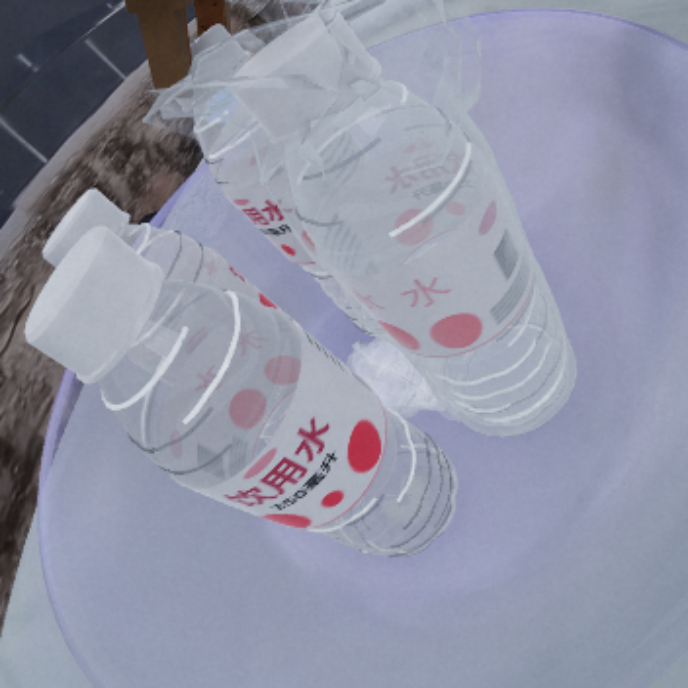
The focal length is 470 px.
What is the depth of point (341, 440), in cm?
12.7
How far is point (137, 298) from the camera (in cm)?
9.4
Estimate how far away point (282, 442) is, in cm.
11.2
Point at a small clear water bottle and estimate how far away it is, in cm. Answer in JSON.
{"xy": [272, 450], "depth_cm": 11.1}
